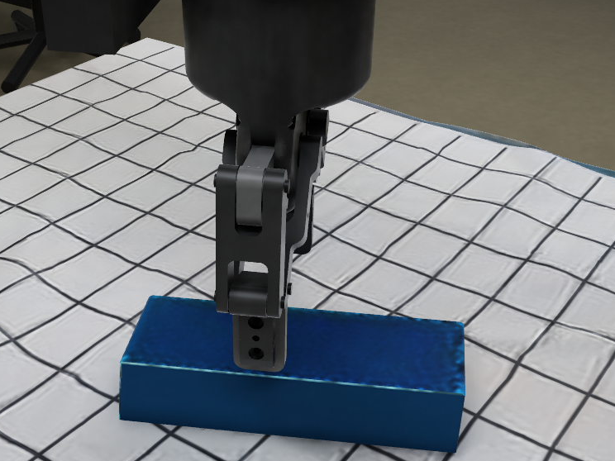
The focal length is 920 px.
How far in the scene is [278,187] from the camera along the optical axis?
324mm

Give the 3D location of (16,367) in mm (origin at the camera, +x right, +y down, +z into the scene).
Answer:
(-149, 70, 470)

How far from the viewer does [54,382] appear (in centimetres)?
46.2

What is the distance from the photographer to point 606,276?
0.552m

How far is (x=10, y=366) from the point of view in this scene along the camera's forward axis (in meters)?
0.470

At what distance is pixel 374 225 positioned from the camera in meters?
0.598

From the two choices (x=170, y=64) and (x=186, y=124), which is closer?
(x=186, y=124)

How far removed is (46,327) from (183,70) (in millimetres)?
369

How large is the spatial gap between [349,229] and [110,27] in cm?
29.3

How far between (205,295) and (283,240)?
19.8 cm

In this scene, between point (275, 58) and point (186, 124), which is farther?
point (186, 124)

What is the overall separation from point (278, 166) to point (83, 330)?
20.1 centimetres

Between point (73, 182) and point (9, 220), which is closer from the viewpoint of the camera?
point (9, 220)

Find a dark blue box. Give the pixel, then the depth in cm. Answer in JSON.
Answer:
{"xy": [173, 353], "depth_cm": 42.9}

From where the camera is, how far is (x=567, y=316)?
51.8 centimetres

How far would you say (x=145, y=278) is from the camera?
542 mm

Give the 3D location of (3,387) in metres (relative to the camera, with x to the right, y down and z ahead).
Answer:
(-0.150, 0.078, 0.457)

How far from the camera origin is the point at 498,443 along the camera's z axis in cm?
43.3
